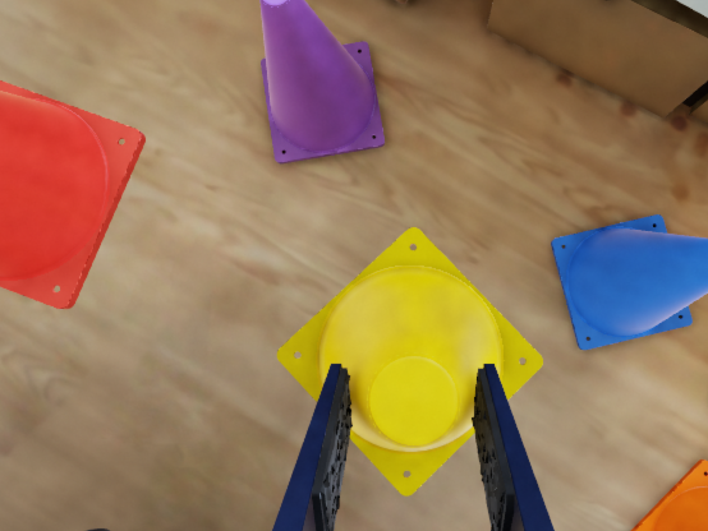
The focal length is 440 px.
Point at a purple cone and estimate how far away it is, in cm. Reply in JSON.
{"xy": [311, 106], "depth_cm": 44.0}
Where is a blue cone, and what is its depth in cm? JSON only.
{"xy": [639, 259], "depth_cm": 38.9}
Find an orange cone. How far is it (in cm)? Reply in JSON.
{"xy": [703, 520], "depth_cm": 43.1}
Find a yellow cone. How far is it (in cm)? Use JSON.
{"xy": [401, 351], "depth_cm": 12.6}
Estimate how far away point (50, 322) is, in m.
0.498
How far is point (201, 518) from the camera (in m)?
0.478
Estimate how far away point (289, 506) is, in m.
0.101
